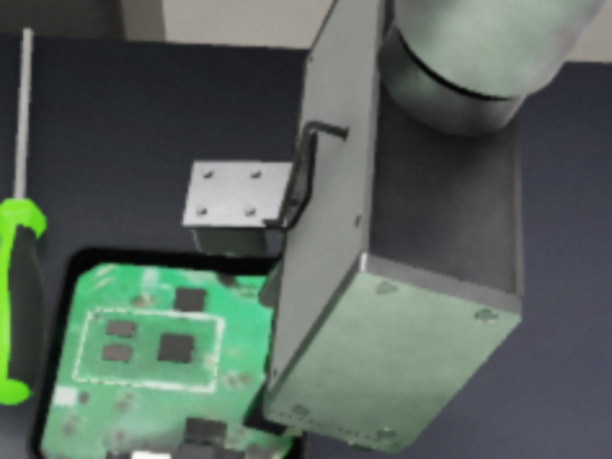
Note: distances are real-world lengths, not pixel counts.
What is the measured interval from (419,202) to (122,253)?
253 mm

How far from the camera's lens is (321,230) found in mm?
388

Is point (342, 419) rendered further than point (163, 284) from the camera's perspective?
No

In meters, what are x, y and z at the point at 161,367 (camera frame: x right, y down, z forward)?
(-0.060, 0.057, 0.552)

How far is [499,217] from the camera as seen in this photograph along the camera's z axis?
14.24 inches

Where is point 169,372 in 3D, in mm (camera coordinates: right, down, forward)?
(-57, 59, 551)

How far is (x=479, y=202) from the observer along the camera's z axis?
36.3cm

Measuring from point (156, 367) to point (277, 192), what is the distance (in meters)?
0.15

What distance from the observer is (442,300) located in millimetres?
343

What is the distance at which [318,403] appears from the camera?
0.39 m

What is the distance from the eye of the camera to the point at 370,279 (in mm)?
339

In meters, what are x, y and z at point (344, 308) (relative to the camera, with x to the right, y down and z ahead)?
(0.010, 0.020, 0.350)

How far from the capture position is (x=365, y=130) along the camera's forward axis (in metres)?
0.37

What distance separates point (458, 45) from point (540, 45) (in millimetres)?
20

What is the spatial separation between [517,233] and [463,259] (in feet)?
0.07

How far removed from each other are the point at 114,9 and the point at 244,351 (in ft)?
1.42

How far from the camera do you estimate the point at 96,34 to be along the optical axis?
0.93 metres

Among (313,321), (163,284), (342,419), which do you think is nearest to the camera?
(313,321)

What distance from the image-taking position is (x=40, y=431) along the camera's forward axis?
1.765 feet

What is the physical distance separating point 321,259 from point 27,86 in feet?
1.05

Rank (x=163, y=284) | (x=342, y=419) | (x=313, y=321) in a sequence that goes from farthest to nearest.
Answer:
1. (x=163, y=284)
2. (x=342, y=419)
3. (x=313, y=321)

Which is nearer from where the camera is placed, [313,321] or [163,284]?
[313,321]
